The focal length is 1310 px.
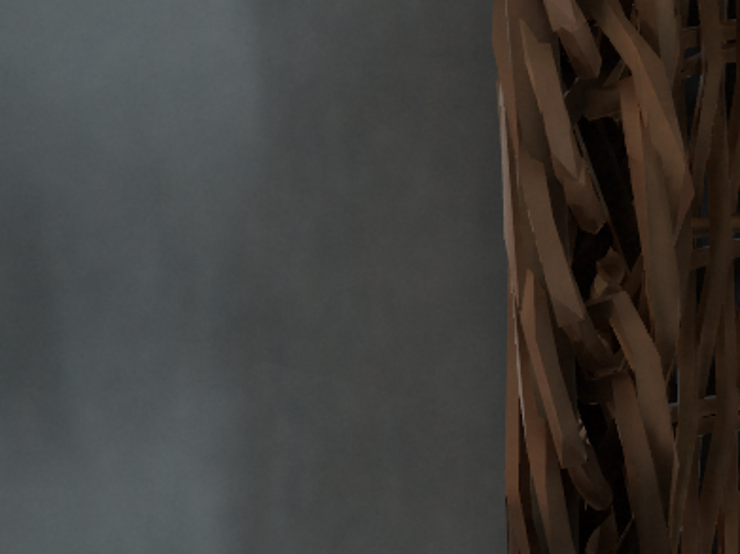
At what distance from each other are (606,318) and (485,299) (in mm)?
64

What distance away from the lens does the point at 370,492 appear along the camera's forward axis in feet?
0.568

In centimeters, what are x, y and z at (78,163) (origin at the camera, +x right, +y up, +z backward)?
(-3.5, 1.4, -16.0)

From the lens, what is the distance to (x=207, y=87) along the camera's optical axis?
16.4cm

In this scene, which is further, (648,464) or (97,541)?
(97,541)

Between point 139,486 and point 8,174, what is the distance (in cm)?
4.1

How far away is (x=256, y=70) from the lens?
166mm

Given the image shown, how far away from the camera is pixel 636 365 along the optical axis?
11.0cm

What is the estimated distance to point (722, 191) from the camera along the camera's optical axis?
0.538ft

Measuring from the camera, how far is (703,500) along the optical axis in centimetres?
17.0

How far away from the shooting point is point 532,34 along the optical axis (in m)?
0.110

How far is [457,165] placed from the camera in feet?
0.571

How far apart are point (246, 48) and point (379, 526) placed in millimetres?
64

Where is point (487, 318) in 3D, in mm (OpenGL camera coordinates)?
(16, -6, -177)

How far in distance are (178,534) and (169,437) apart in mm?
12

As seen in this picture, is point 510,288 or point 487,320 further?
point 487,320
